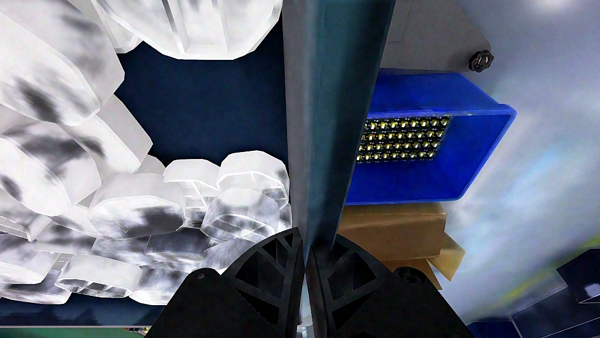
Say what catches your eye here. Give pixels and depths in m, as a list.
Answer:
- board panel (399, 145): 1.016 m

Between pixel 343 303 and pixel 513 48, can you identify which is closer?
pixel 343 303

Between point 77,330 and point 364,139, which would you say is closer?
point 77,330

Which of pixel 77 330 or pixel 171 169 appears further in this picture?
pixel 77 330

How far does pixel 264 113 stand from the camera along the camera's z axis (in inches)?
4.91

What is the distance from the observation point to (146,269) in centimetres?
19.0

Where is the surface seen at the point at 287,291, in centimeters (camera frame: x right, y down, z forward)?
(-0.3, 3.2, 6.4)

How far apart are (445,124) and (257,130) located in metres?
1.004

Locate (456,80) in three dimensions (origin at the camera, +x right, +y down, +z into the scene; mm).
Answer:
(542, -305, 841)

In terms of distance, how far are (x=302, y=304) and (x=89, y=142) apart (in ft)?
0.475

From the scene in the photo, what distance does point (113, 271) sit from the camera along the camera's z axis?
17.1 cm

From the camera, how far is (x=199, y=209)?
0.172m

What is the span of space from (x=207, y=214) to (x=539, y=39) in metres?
1.177

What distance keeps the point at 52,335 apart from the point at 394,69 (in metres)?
1.231

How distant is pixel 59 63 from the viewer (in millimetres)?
67

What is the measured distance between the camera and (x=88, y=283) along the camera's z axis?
0.165 metres

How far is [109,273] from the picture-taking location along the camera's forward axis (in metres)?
0.169

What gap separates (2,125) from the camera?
0.092 m
